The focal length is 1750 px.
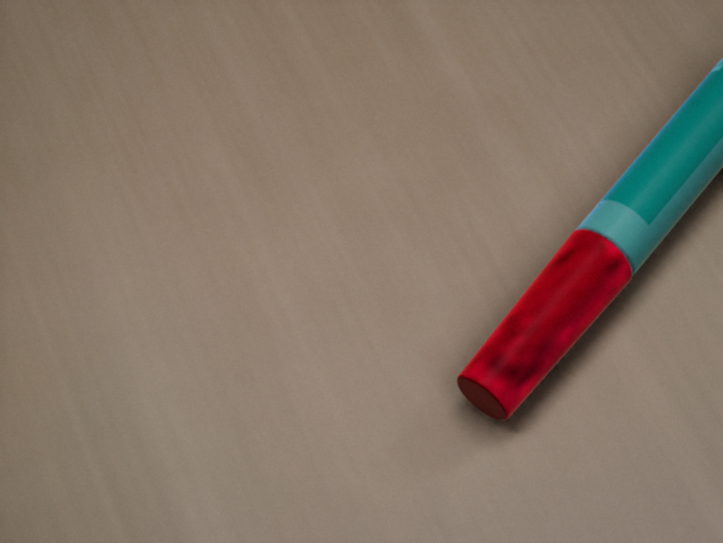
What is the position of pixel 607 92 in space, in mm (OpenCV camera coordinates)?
(59, -43, 416)

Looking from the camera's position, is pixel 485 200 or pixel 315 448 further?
pixel 485 200

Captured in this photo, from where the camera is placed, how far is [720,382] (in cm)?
37.4

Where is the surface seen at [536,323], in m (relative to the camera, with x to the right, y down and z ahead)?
(0.037, 0.011, 0.368)

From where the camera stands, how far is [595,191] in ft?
1.32

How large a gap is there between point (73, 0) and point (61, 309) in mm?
92

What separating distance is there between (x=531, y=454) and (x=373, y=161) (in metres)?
0.09

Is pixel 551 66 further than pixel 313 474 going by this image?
Yes

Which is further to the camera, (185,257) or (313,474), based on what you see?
(185,257)

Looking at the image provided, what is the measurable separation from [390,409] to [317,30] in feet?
0.35

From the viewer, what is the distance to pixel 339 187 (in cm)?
41.1

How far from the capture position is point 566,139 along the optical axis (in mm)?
410

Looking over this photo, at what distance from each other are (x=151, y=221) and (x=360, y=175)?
5.0 centimetres

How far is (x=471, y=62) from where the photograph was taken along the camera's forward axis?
425 mm

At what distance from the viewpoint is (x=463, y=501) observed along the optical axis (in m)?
0.37

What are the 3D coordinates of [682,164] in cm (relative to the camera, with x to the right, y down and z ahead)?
(7.1, -2.4, 38.5)

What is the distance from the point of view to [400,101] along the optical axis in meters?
0.42

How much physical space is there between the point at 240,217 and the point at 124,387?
50 millimetres

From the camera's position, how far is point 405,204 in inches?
15.99

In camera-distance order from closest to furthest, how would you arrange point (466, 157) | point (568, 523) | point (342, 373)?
point (568, 523), point (342, 373), point (466, 157)

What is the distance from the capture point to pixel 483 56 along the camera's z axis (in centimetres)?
42.6

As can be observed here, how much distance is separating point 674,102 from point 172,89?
12.2 centimetres

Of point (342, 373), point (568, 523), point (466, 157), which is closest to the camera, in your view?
point (568, 523)
